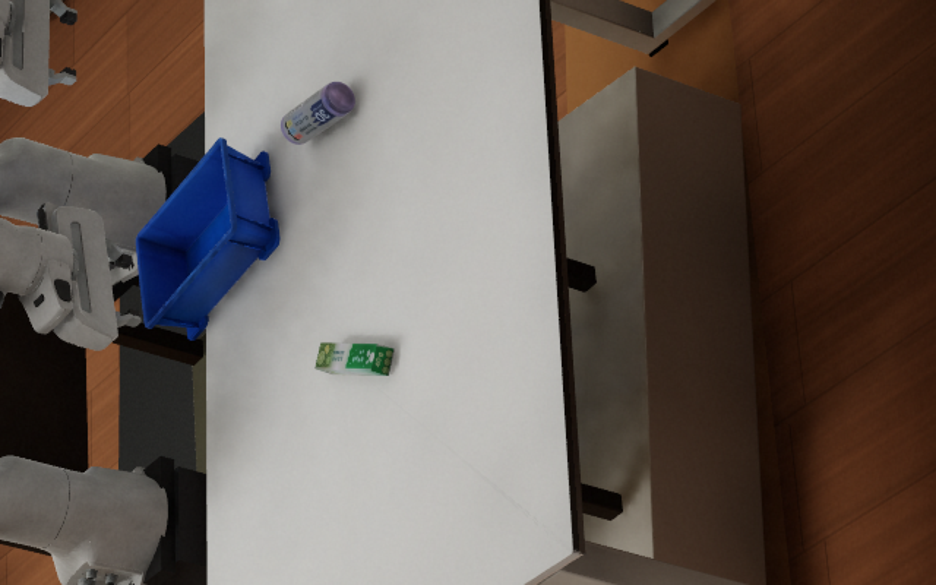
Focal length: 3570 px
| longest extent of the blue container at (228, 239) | 0.9 ft |
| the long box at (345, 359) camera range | 14.5 ft |
